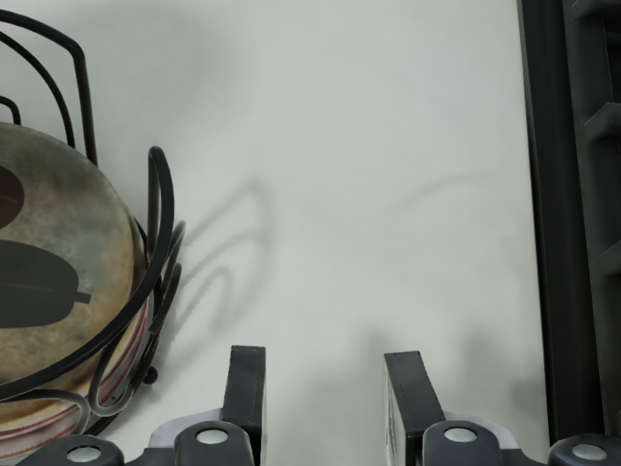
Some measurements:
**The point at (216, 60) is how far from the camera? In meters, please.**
Around 0.380m.

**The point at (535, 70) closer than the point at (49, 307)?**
nope

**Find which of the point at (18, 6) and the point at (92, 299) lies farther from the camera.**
The point at (18, 6), I'd say.

